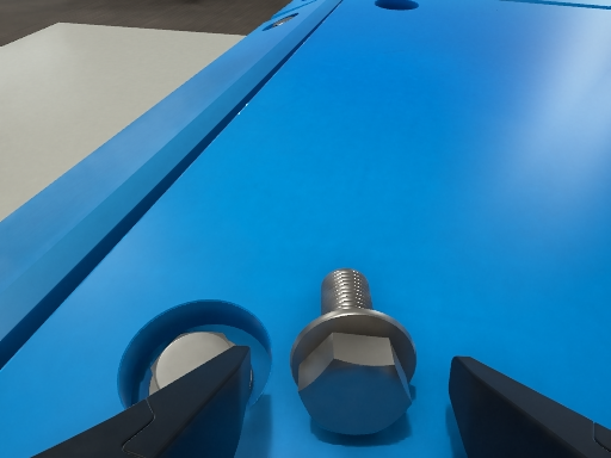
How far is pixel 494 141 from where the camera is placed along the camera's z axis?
22.6cm

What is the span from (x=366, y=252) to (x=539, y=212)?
0.267 ft

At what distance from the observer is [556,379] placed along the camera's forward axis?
12.4cm

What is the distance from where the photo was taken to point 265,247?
164 mm

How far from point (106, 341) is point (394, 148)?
6.30 inches

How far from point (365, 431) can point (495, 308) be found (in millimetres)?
67

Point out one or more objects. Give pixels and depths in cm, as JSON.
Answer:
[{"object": "silver bolt", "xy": [360, 382], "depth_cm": 9.6}]

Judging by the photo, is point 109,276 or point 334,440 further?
point 109,276

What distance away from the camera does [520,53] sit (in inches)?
12.92

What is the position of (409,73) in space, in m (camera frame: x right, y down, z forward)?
(0.073, -0.110, 0.295)

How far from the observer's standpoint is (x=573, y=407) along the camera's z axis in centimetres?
11.8

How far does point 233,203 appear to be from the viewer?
184 mm

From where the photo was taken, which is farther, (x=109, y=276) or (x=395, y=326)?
(x=109, y=276)

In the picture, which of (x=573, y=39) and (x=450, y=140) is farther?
(x=573, y=39)

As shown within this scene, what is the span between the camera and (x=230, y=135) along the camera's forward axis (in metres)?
0.228

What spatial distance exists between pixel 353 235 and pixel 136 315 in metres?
0.085

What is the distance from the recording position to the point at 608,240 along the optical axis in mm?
169

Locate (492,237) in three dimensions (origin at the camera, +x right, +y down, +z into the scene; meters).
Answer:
(0.075, 0.004, 0.169)
